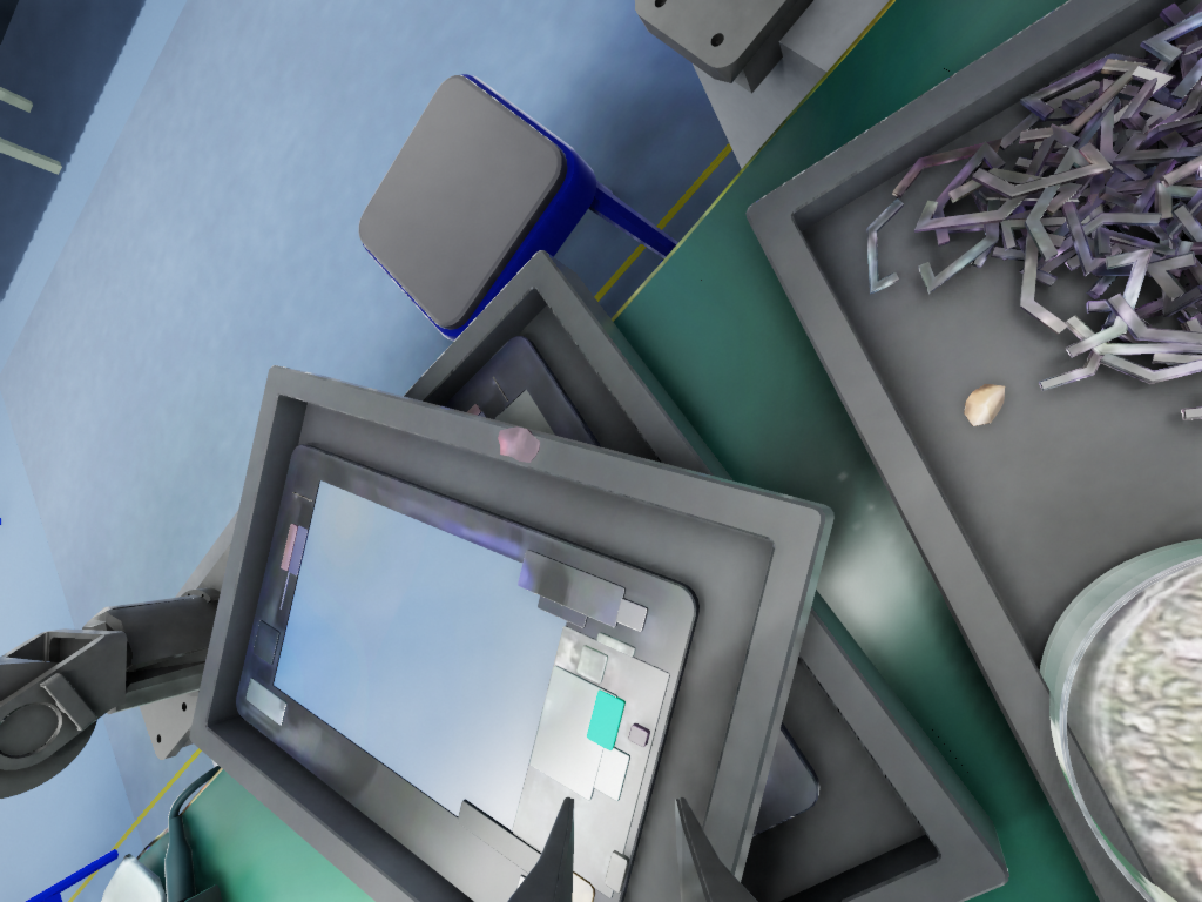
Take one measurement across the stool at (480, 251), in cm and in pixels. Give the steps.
Actual span ≈ 27.1 cm
Edges: (424, 315), (572, 149)
Span in the image = √((572 - 424)² + (315 - 149)²) = 222 px
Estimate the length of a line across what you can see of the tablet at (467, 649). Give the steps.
Actual span ≈ 15.9 cm
Edges: (397, 840), (515, 521)
Span in the image = √((515 - 397)² + (840 - 521)²) = 340 px
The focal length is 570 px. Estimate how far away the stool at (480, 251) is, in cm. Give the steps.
Depth = focal length × actual span / span in the image = 570 × 27.1 / 222 = 69.6 cm
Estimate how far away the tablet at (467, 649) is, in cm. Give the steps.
Depth = focal length × actual span / span in the image = 570 × 15.9 / 340 = 26.7 cm
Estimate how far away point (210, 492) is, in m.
1.73
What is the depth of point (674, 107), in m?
1.11
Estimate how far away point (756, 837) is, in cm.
22.6
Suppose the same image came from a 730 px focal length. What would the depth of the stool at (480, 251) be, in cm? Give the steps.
Depth = focal length × actual span / span in the image = 730 × 27.1 / 222 = 89.1 cm
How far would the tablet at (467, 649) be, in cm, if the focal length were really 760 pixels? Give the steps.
Depth = focal length × actual span / span in the image = 760 × 15.9 / 340 = 35.5 cm
